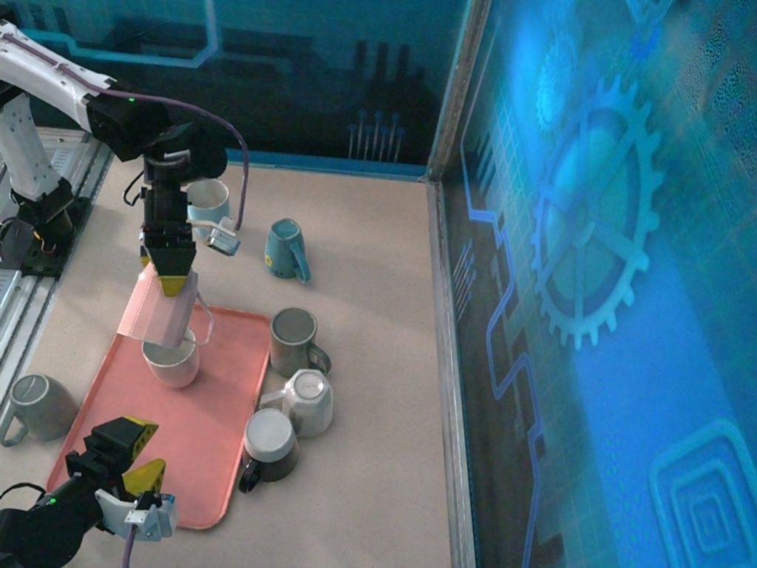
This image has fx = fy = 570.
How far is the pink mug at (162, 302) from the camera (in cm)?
74.6
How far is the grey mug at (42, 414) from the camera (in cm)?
84.6
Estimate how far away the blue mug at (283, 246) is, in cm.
115.0
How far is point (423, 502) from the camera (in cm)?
90.1
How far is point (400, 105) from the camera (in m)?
1.245
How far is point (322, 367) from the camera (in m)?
1.020
